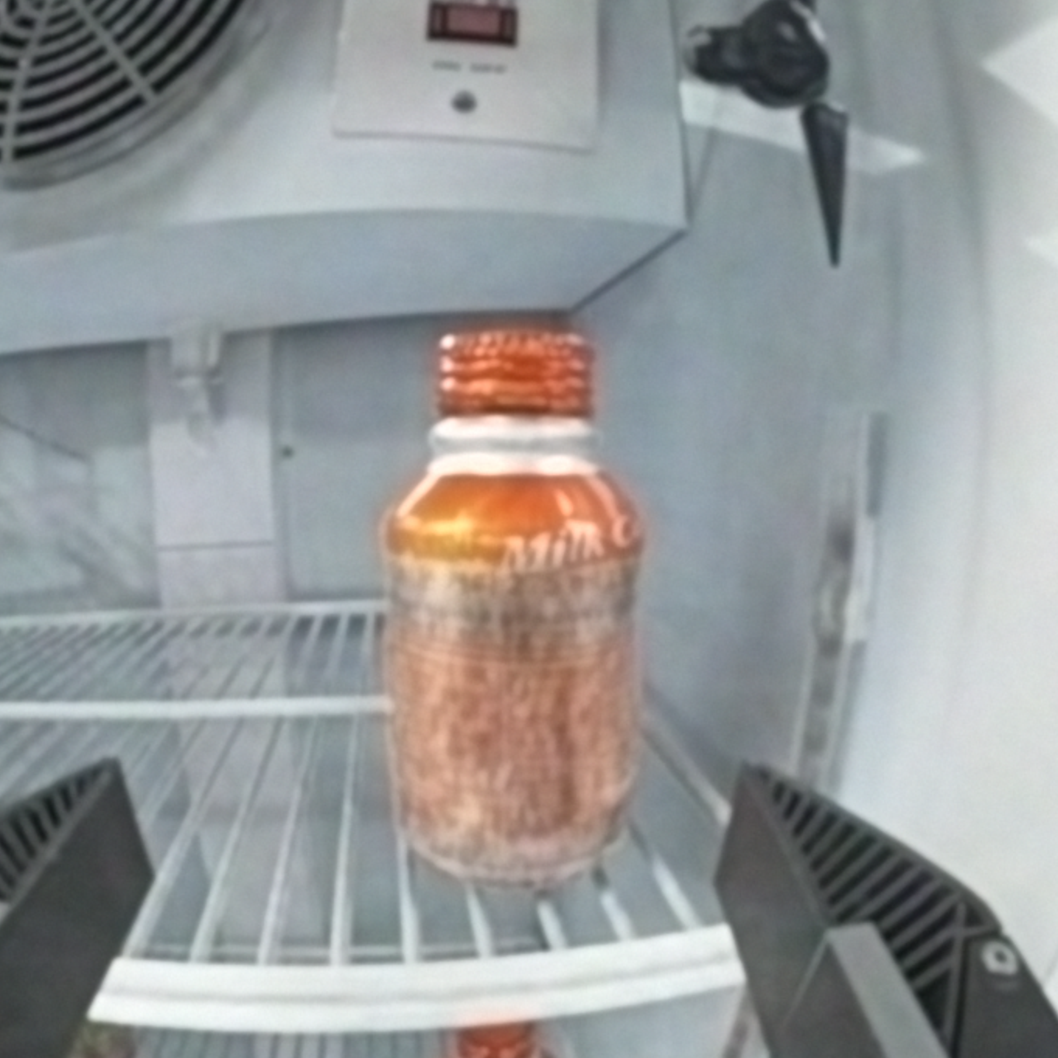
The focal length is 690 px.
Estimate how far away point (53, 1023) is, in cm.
6.9
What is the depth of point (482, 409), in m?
0.141
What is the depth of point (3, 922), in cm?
6.3
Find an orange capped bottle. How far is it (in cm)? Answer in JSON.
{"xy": [538, 629], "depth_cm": 13.8}
